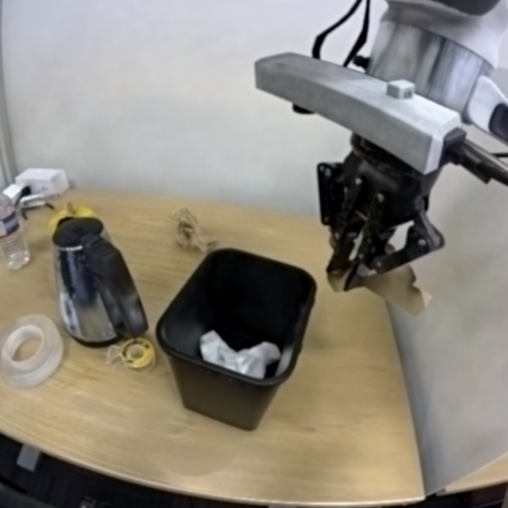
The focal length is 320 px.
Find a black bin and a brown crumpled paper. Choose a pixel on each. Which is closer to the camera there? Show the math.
Black bin: at (211, 301), depth ≈ 45.9 cm
Brown crumpled paper: at (190, 233), depth ≈ 65.8 cm
Comparison: 45.9 < 65.8
Closer to the camera: black bin
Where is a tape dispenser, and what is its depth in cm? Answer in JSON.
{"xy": [145, 361], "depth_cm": 43.4}
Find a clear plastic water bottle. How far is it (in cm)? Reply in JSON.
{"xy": [6, 226], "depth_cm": 46.9}
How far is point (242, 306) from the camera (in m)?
0.487
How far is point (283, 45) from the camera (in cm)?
60.3
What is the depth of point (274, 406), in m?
0.439
